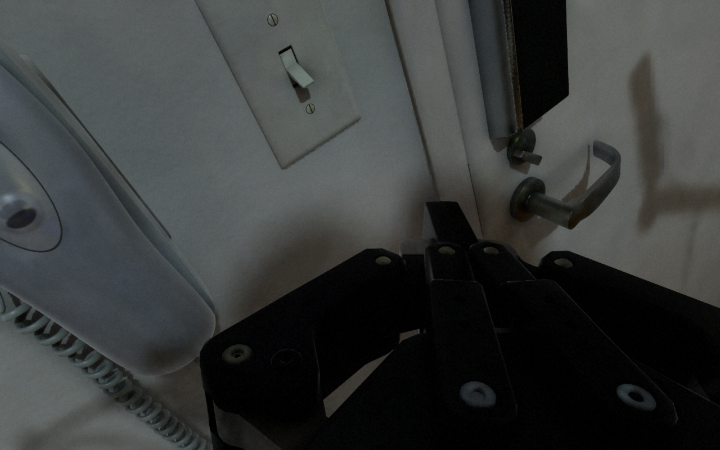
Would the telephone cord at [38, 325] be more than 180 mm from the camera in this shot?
Yes
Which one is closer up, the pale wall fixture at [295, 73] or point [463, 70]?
The pale wall fixture at [295, 73]
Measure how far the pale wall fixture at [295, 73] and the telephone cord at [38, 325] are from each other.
About 201 mm
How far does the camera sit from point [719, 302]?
About 1215 mm
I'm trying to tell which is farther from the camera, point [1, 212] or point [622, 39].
Point [622, 39]
